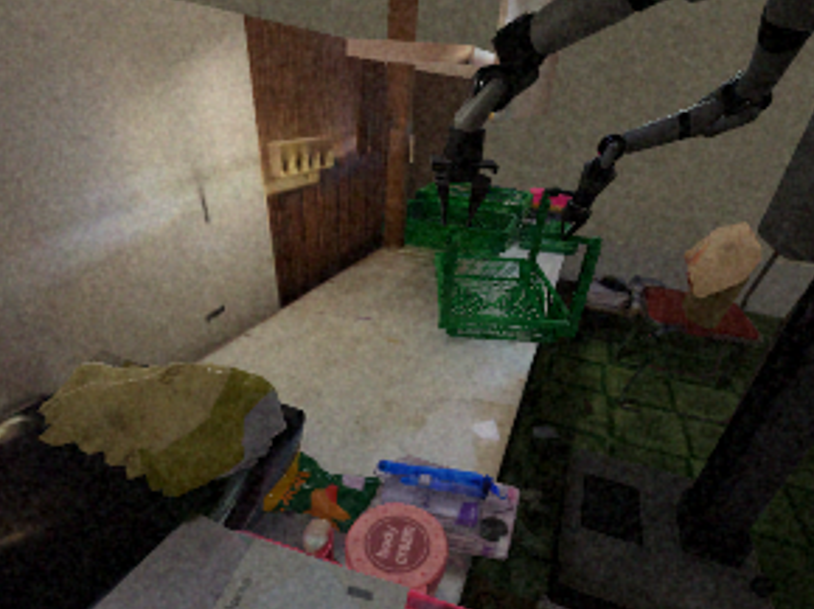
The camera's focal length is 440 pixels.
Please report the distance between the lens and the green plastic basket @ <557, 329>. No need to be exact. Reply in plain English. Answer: From the viewpoint of this photo, the green plastic basket @ <557, 329> is 84 centimetres away.
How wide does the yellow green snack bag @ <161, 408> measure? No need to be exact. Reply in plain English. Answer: The breadth of the yellow green snack bag @ <161, 408> is about 10 centimetres.
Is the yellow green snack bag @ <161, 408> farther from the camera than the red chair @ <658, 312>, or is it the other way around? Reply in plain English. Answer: Between the yellow green snack bag @ <161, 408> and the red chair @ <658, 312>, the object deeper in the scene is the red chair.
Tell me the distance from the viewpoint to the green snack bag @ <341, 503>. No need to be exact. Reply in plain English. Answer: In this image, the depth of the green snack bag @ <341, 503> is roughly 48 centimetres.
